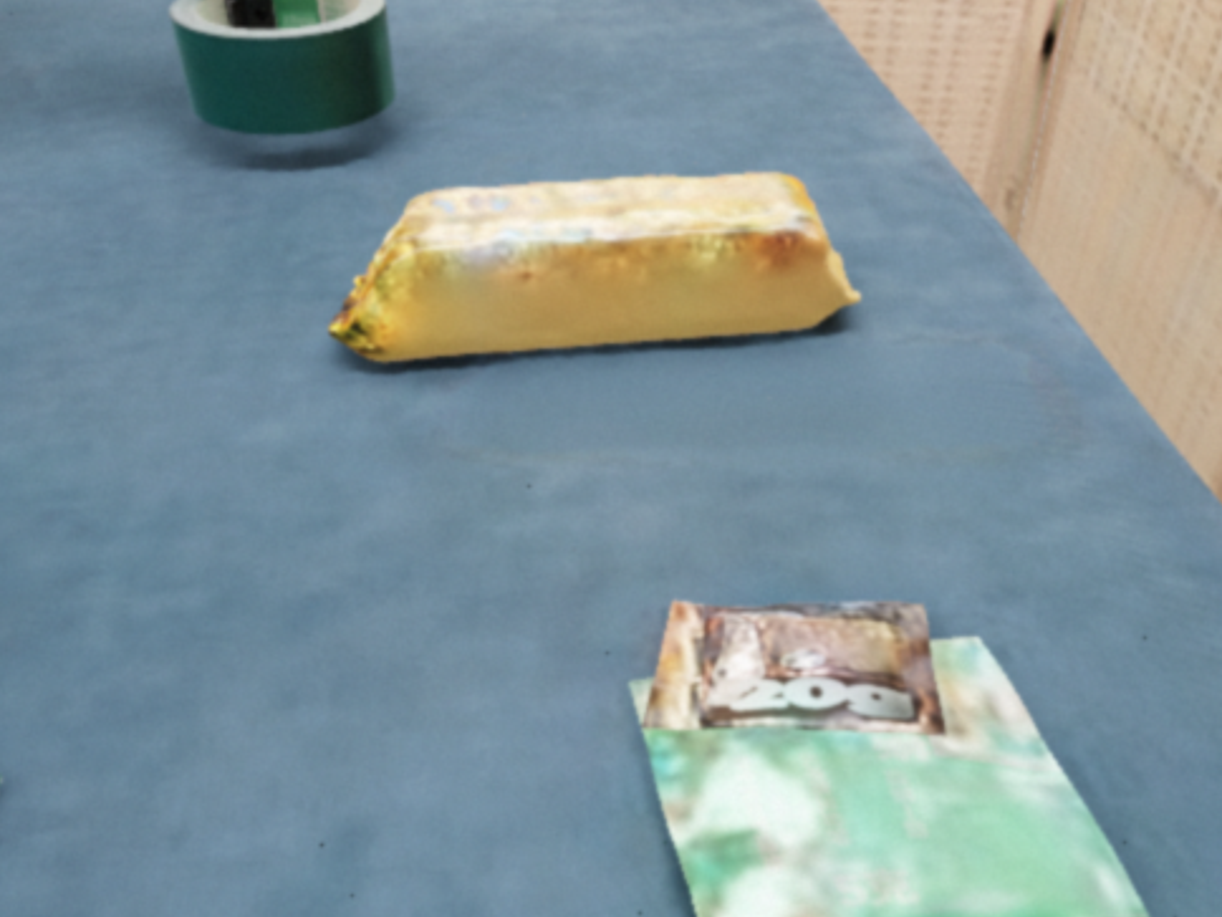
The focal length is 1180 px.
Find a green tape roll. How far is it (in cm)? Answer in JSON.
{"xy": [319, 41], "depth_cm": 53.4}
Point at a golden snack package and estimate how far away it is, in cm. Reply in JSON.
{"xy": [468, 284], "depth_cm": 41.5}
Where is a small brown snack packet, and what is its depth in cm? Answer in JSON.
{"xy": [879, 650], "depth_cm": 31.7}
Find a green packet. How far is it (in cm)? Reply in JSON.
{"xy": [758, 867], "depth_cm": 26.3}
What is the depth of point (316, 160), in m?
0.577
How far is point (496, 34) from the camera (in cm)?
72.8
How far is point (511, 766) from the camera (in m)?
0.294
